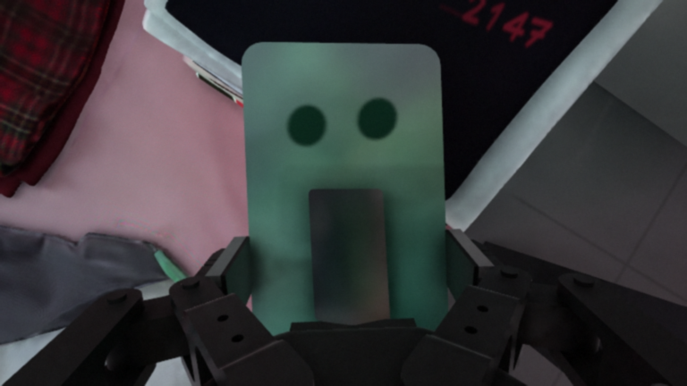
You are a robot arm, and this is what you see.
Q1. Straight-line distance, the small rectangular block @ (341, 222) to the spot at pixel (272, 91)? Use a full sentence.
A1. The small rectangular block @ (341, 222) and the spot at pixel (272, 91) are 2.4 inches apart.

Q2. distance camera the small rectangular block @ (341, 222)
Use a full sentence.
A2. Measured from the camera, the small rectangular block @ (341, 222) is 5.4 inches away.

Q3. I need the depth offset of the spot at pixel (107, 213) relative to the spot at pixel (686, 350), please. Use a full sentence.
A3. From the camera, the spot at pixel (107, 213) is more distant than the spot at pixel (686, 350) by 10.8 inches.

